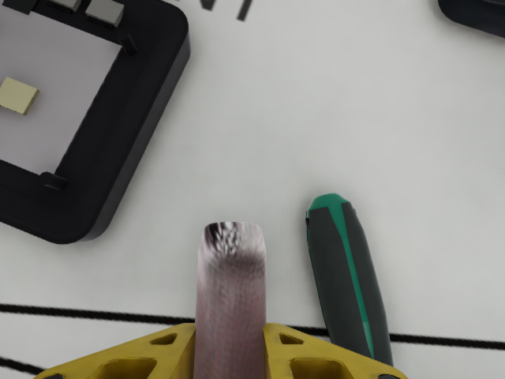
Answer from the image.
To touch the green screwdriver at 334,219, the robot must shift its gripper 4 centimeters right, 2 centimeters up and 4 centimeters forward.
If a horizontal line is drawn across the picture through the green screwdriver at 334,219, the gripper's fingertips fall below it.
